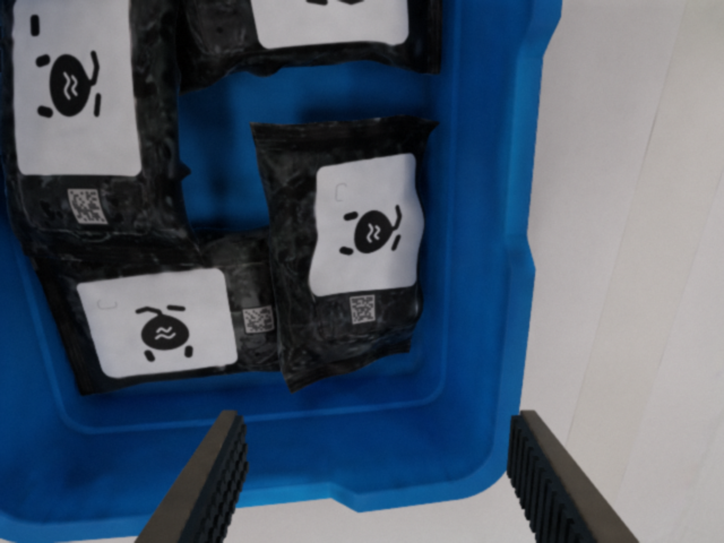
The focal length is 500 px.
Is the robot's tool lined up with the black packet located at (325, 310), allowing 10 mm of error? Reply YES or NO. NO
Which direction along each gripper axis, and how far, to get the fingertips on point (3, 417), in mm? left 160 mm, down 31 mm, forward 54 mm
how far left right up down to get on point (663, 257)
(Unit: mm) right 173 mm, up 18 mm
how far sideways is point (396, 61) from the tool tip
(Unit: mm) right 10 mm
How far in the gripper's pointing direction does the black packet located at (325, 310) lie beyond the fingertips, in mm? ~87 mm
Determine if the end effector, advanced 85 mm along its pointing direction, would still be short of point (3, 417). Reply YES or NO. NO
